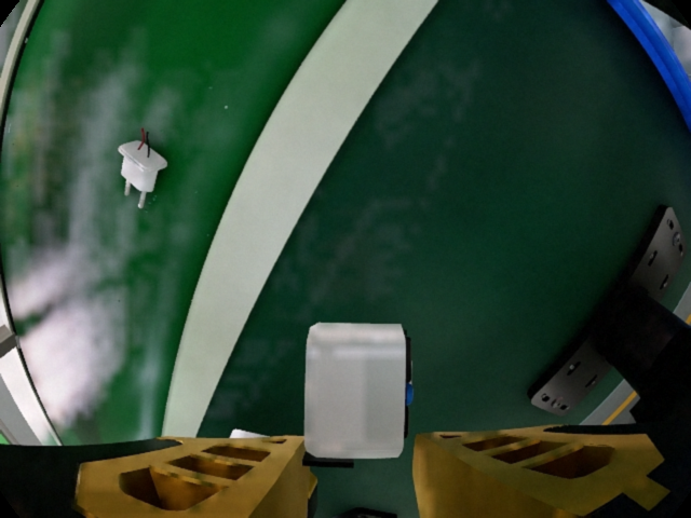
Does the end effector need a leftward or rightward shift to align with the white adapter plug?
left
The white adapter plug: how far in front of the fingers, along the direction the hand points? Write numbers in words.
seventy-four millimetres
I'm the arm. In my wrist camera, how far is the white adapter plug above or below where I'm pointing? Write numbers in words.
up by one hundred seven millimetres
